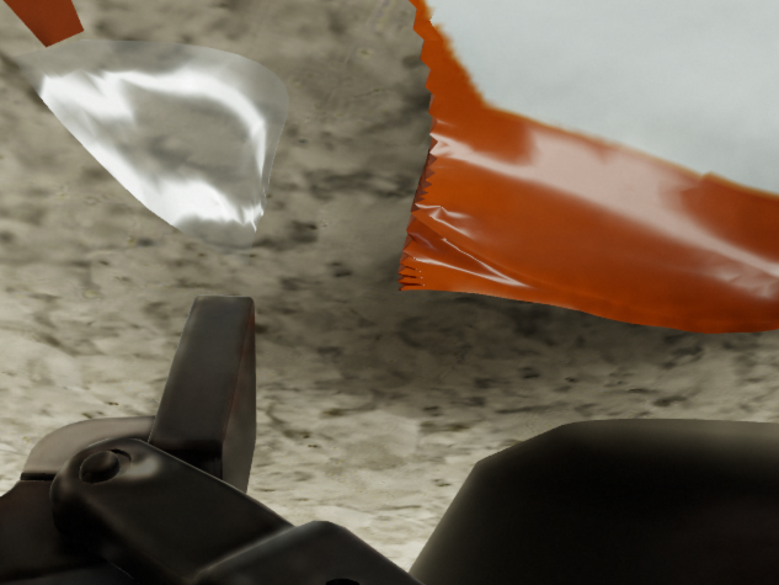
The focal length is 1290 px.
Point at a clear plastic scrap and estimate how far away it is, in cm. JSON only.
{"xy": [214, 132], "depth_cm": 19.3}
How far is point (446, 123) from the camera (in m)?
0.171
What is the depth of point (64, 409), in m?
0.365
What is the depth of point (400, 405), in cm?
35.5
